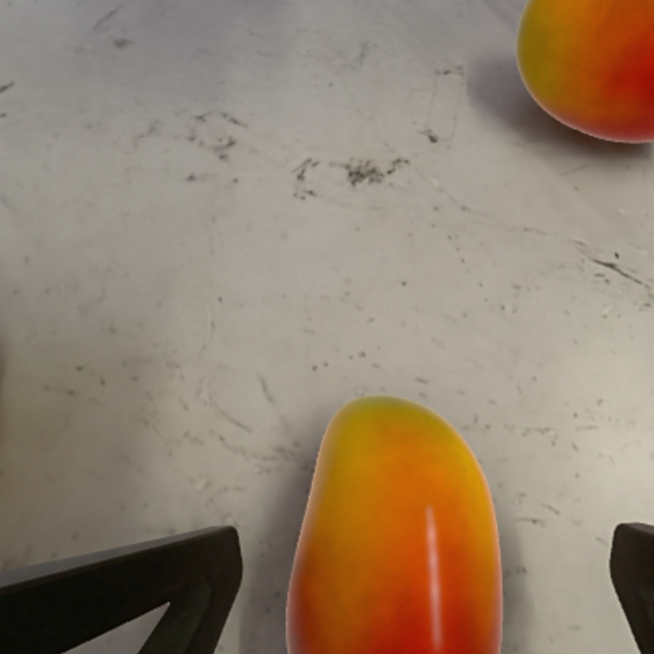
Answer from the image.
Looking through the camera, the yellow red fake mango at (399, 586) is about 5.5 centimeters away.
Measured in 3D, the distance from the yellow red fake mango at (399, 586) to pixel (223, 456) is 8.6 centimeters.
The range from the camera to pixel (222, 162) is 20.6 centimeters.
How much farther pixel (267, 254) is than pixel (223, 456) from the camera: 4.4 centimeters.
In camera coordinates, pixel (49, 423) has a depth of 15.1 centimeters.
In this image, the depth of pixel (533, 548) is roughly 8.9 centimeters.
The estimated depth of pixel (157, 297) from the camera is 17.2 centimeters.
